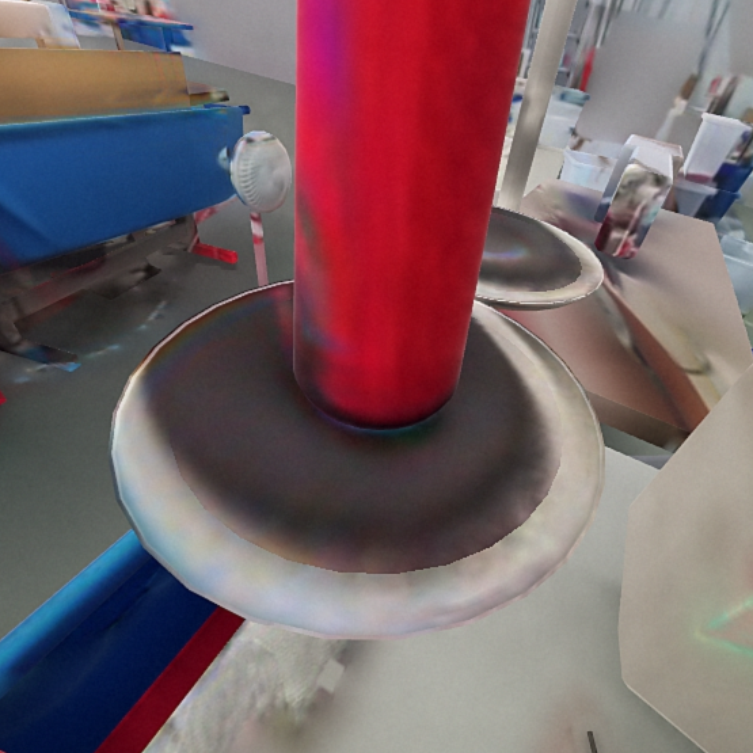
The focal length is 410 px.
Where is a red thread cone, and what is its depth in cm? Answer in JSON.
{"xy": [387, 307], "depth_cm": 8.3}
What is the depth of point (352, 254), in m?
0.08
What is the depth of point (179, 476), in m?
0.09
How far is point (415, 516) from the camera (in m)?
0.09
